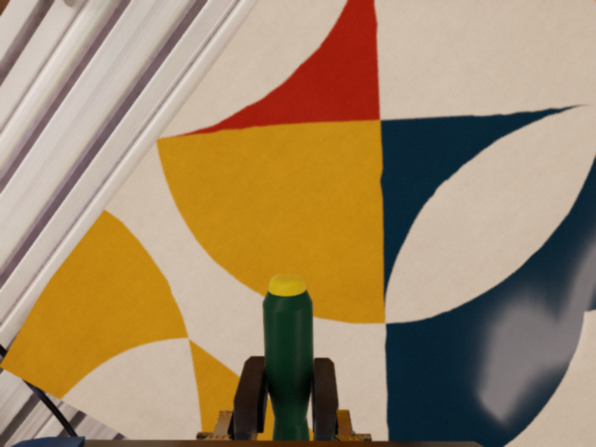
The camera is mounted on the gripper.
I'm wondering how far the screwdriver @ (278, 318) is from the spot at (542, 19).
~28.3 centimetres
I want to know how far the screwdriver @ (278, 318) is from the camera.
~17.9 centimetres
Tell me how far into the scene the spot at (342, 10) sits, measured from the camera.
~30.0 centimetres
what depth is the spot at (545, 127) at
~32.2 centimetres
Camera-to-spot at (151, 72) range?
~32.0 centimetres
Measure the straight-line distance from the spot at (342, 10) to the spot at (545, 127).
~17.2 centimetres
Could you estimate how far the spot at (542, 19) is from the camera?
~30.2 centimetres
